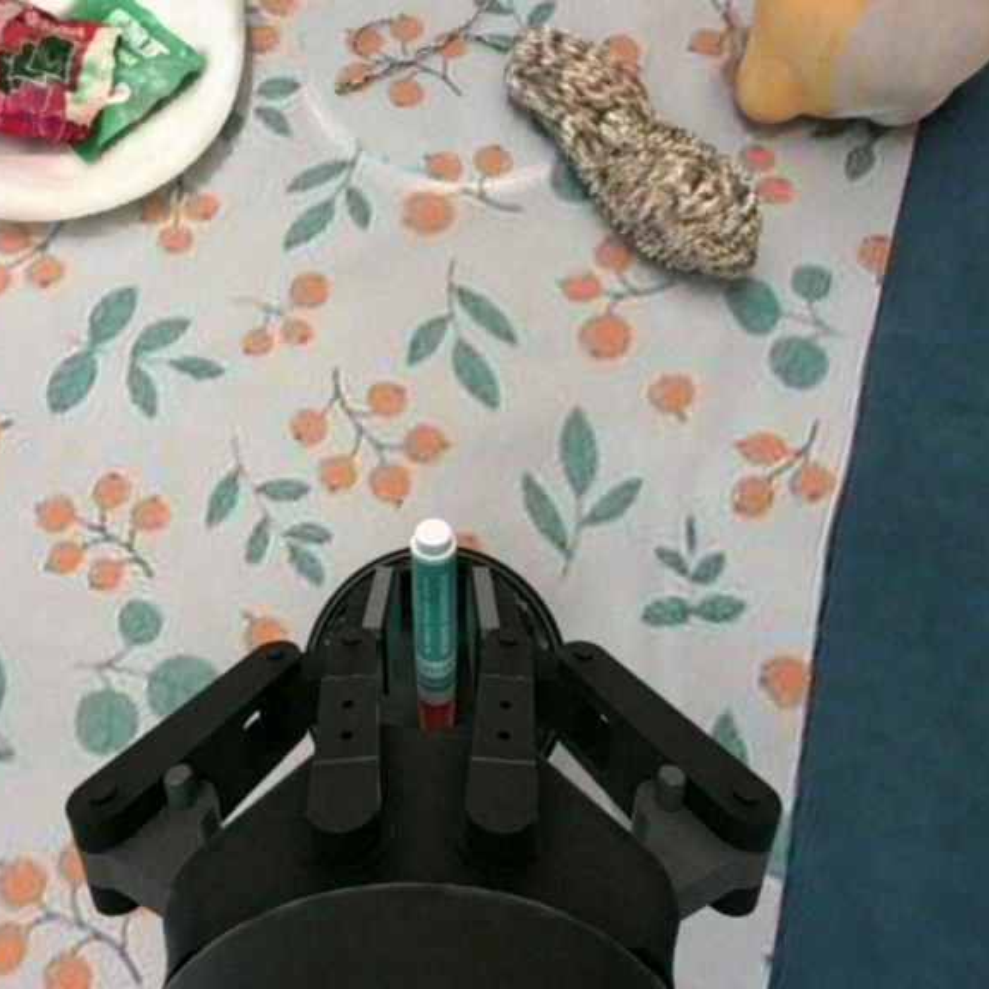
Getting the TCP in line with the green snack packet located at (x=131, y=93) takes eighteen centimetres left and nineteen centimetres up.
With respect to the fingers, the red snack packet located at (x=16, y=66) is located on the left.
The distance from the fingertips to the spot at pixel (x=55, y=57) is thirty-nine centimetres.
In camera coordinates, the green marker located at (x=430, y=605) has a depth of twenty-one centimetres.
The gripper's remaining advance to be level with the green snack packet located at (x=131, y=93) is twenty-six centimetres.
